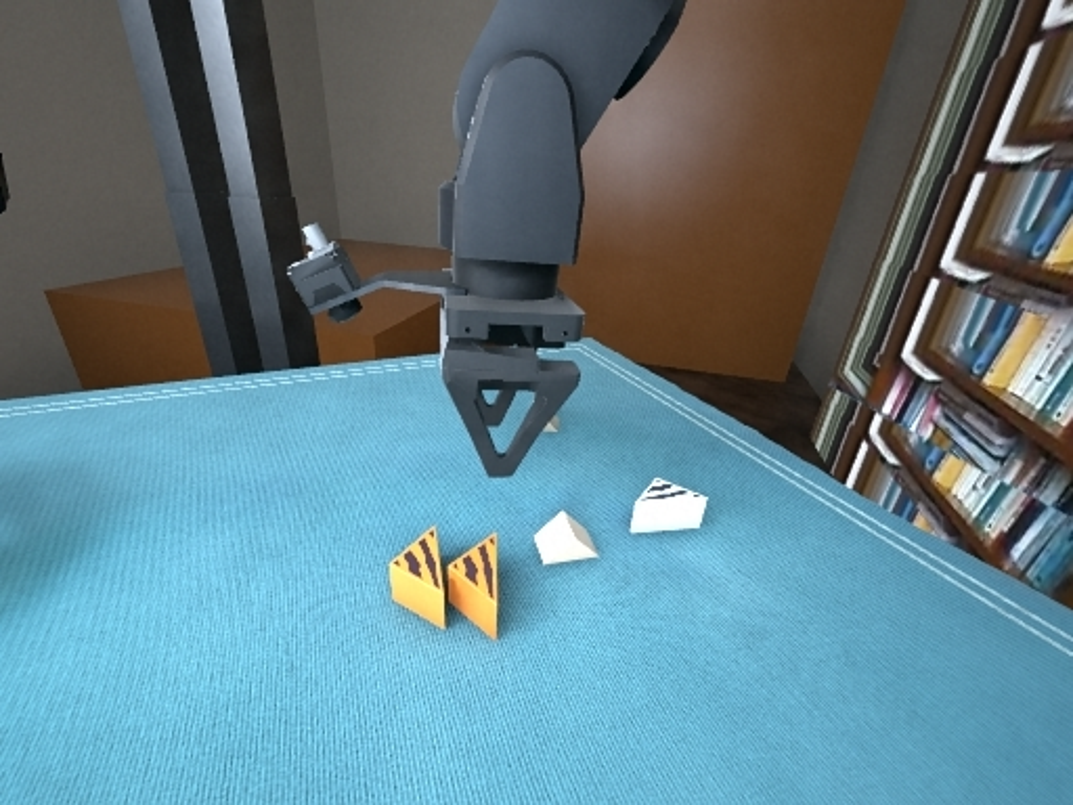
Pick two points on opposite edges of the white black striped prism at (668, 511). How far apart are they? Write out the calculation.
Actual size ≈ 3.6 cm
Opposite edges: (668, 482), (668, 530)
Size in the image = 530 - 482 = 48 px
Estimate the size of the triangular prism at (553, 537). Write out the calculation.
Actual size ≈ 3.9 cm
Opposite edges: (535, 540), (588, 533)
Size in the image = sqrt((588 - 535)^2 + (540 - 533)^2) = 53 px
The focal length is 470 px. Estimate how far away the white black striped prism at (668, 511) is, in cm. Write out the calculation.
Distance from the camera = focal length * actual size / size in the image = 470 * 3.6 / 48 = 35.2 cm
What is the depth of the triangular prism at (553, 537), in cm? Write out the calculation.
Distance from the camera = focal length * actual size / size in the image = 470 * 3.9 / 53 = 34.6 cm
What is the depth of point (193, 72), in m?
0.599
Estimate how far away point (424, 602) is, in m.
0.269
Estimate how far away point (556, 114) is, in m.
0.191
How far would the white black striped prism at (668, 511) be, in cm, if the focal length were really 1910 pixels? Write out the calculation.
Distance from the camera = focal length * actual size / size in the image = 1910 * 3.6 / 48 = 143.2 cm
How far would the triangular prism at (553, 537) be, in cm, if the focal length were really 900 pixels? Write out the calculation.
Distance from the camera = focal length * actual size / size in the image = 900 * 3.9 / 53 = 66.2 cm
